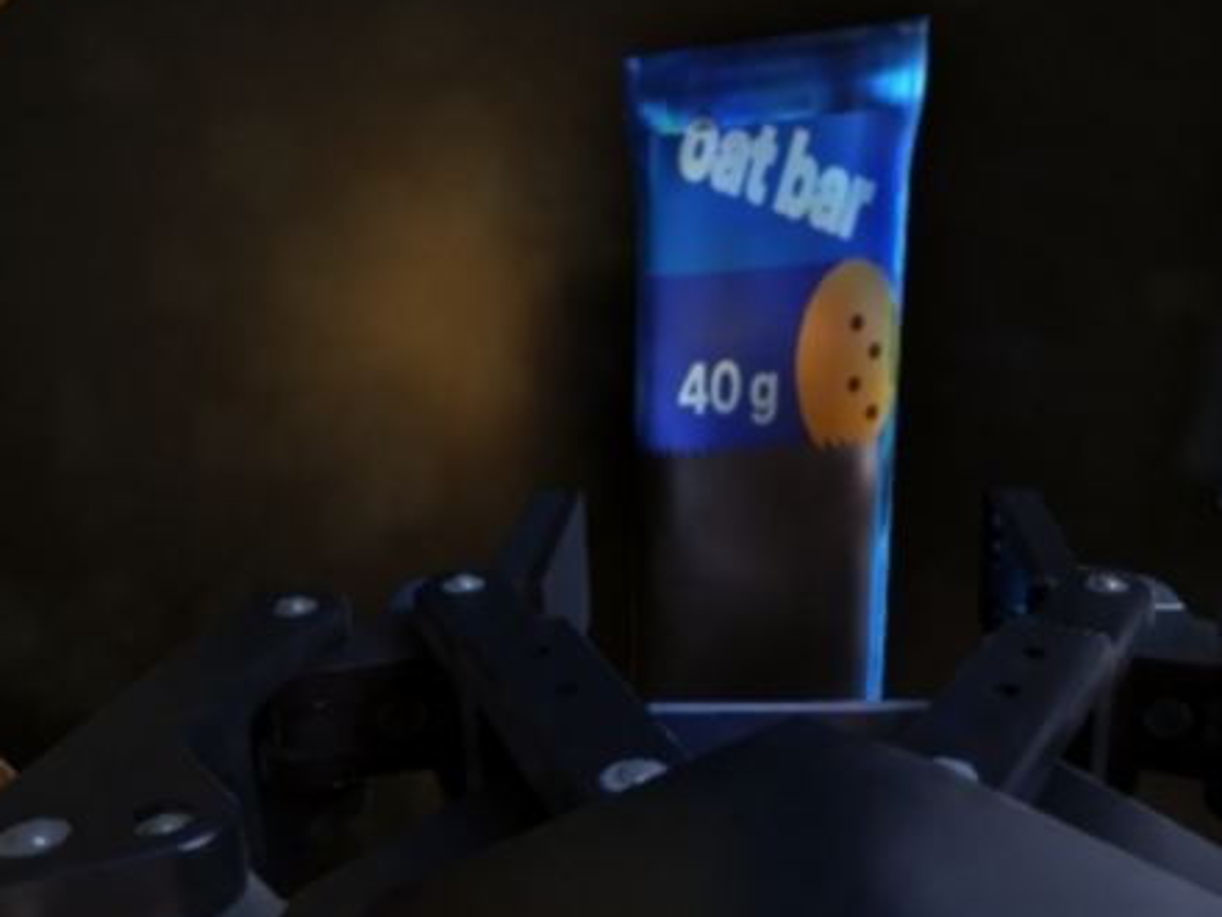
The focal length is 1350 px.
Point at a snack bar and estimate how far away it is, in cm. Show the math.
Position in the image: (765, 143)
Edges: (636, 363), (896, 359)
Size in the image = √((896 - 636)² + (363 - 359)²) = 260 px
Actual size ≈ 4.1 cm
Distance from the camera = focal length · actual size / size in the image = 1350 · 4.1 / 260 = 21.3 cm
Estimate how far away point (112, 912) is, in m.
0.109
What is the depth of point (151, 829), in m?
0.113
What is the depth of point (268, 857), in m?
0.146
